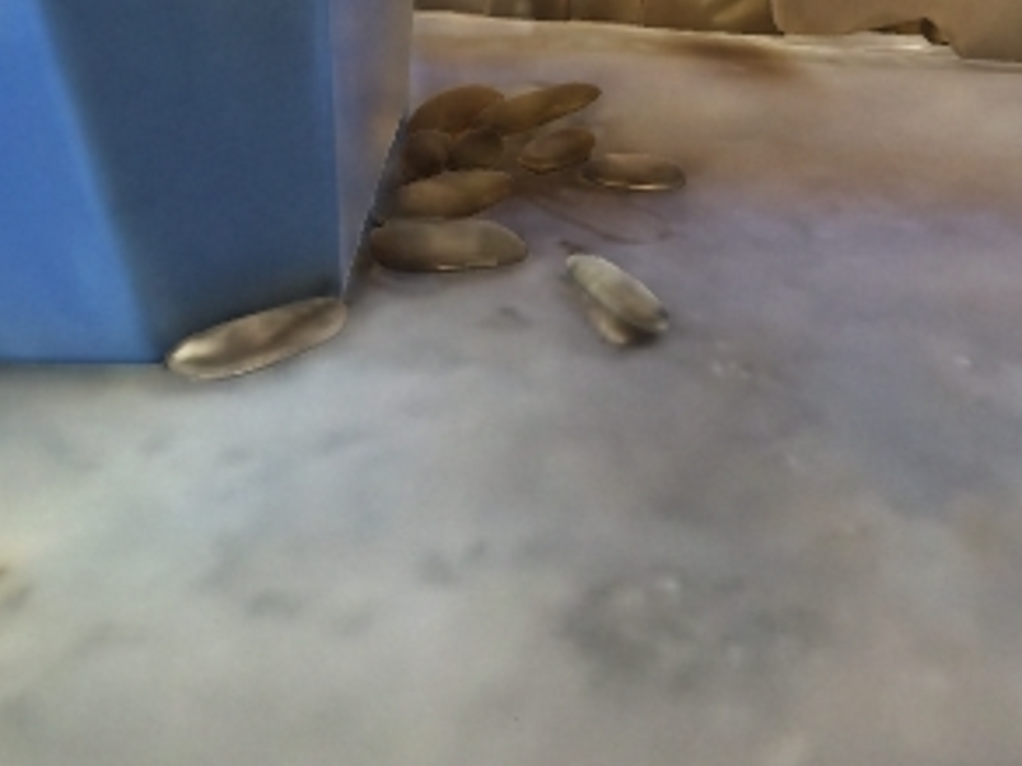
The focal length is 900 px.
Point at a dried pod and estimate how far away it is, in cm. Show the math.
Location: (421, 243)
Endpoints: (371, 244), (524, 244)
Size in pixels = 524 − 371 = 153 px
Actual size ≈ 4.6 cm
Distance = focal length × actual size ÷ size in pixels = 900 × 4.6 ÷ 153 = 27.1 cm
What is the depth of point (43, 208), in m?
0.194
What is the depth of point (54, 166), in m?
0.187
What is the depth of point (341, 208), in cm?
24.1
